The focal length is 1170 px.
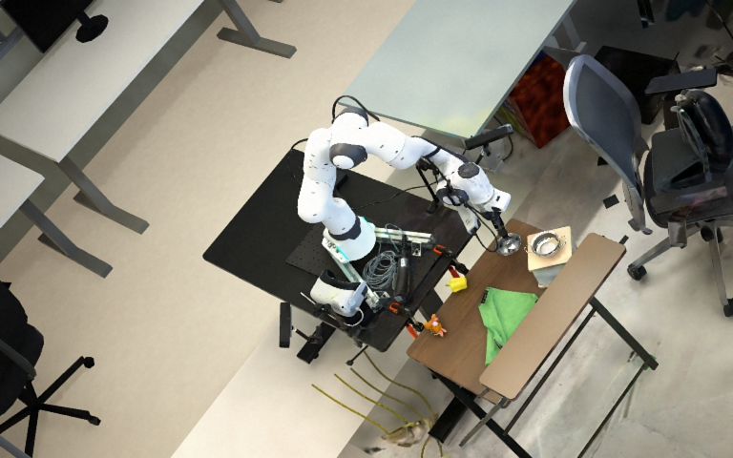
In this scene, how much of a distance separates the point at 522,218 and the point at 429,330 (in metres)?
1.25

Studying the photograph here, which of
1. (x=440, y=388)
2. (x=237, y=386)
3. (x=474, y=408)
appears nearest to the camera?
(x=474, y=408)

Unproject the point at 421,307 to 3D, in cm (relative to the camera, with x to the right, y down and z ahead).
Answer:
(19.9, 28.5, 425.8)

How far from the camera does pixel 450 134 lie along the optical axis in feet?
14.99

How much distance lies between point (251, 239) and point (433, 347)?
40.03 inches

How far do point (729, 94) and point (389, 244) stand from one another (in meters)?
1.78

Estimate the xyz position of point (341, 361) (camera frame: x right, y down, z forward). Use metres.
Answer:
(-0.110, 0.573, 5.091)

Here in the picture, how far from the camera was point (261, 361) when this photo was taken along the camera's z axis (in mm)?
5291

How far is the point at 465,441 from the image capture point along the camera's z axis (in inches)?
173.47

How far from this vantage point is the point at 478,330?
395.9 centimetres

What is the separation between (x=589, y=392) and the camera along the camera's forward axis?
14.655 ft

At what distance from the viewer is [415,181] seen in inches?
218.99

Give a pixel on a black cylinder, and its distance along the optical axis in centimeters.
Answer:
(400, 285), 409.7 centimeters

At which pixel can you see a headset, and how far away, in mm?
(344, 294), 4062 mm

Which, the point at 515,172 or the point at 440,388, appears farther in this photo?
the point at 515,172

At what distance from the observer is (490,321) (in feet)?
12.96

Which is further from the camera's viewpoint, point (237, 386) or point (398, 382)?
point (237, 386)

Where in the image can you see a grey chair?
(597,115)

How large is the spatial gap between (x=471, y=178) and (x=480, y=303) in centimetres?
47.0

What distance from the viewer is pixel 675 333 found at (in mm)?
4461

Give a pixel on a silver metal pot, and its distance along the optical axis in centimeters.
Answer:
(541, 249), 390.9 centimeters
